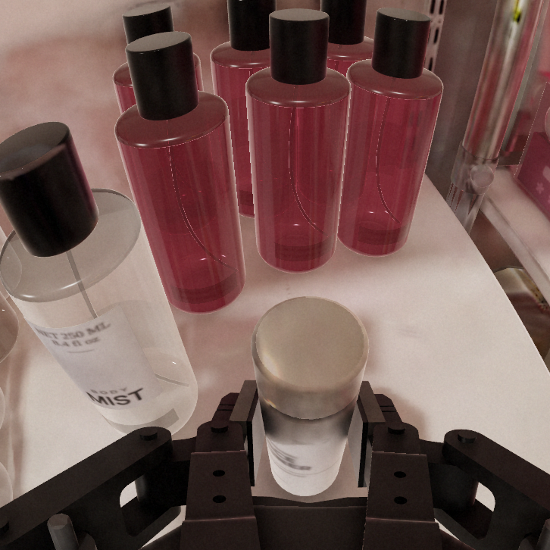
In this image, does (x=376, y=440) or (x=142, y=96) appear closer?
(x=376, y=440)

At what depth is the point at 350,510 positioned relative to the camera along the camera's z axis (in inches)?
2.98

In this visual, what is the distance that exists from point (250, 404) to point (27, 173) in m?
0.09

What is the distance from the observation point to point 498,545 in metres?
0.08

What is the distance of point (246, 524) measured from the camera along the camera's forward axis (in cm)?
6.0

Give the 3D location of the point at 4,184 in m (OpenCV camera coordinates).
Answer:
(-0.074, -0.028, 0.106)

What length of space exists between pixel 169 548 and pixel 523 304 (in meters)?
0.51

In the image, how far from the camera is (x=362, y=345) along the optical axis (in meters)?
0.12

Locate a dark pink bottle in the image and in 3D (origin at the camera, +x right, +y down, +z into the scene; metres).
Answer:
(302,198), at (0.015, -0.042, 0.240)

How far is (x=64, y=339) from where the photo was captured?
0.14 metres

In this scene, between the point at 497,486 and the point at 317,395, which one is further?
the point at 317,395

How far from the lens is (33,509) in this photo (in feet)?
0.23

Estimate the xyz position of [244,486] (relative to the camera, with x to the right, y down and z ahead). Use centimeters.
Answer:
(-0.6, 3.9, 7.5)

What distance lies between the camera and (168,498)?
10.2 cm

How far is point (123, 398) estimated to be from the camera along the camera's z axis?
17.1cm

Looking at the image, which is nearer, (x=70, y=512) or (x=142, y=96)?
(x=70, y=512)

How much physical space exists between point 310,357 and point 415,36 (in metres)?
0.17
